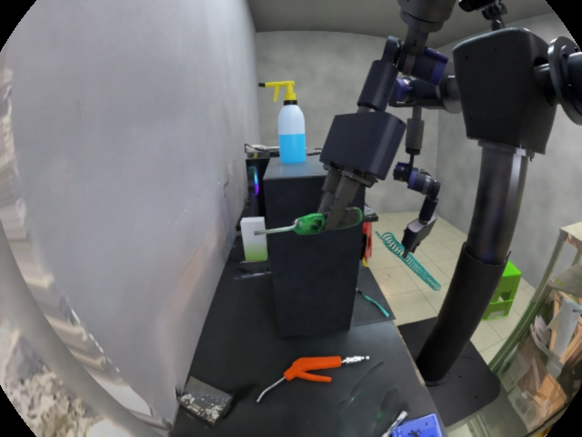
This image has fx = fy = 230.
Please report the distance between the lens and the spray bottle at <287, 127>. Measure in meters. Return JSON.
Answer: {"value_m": 0.555}
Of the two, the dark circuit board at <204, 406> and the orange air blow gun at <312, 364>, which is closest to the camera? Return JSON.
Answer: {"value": "dark circuit board"}
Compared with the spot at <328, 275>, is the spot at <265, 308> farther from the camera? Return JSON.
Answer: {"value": true}
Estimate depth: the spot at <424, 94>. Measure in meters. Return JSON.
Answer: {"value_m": 0.614}
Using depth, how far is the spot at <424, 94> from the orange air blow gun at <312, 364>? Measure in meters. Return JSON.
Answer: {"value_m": 0.888}
